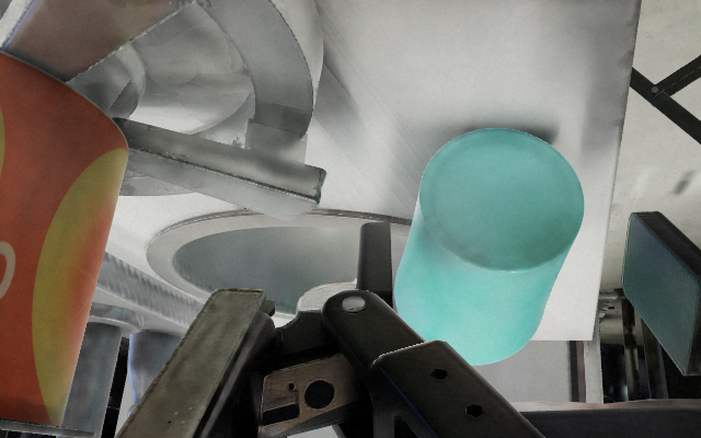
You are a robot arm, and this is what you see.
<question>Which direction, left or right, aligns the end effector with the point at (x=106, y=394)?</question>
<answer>Left</answer>
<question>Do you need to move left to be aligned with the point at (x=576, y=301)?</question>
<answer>No</answer>
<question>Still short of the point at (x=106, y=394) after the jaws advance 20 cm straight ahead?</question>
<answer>No</answer>
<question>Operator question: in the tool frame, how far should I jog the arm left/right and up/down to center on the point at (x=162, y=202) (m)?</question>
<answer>0.105 m to the left; 0.013 m down</answer>
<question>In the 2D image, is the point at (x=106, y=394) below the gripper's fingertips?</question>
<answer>Yes</answer>
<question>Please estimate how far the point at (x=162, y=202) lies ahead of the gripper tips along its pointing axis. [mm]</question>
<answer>Approximately 59 mm</answer>
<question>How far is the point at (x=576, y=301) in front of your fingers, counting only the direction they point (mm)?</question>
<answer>Approximately 116 mm</answer>
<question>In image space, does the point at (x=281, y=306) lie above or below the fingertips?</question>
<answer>Below</answer>
